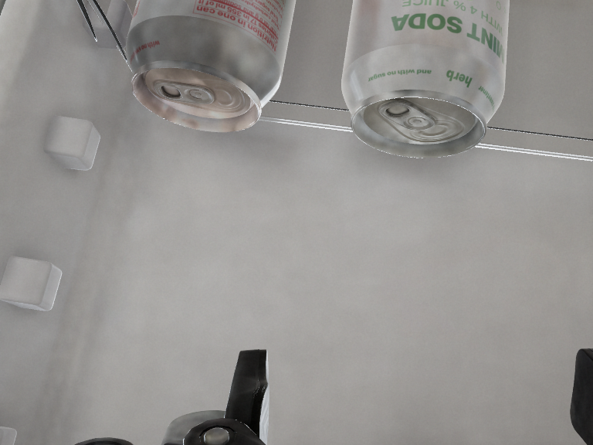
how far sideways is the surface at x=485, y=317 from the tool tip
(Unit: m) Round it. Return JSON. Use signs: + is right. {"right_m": 0.06}
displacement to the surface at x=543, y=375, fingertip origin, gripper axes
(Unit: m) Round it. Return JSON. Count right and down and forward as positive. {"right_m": 0.08, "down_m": 0.05, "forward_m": 0.10}
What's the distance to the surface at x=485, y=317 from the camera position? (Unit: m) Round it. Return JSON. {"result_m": 0.28}
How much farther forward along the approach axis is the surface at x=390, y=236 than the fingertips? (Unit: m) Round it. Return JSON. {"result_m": 0.13}
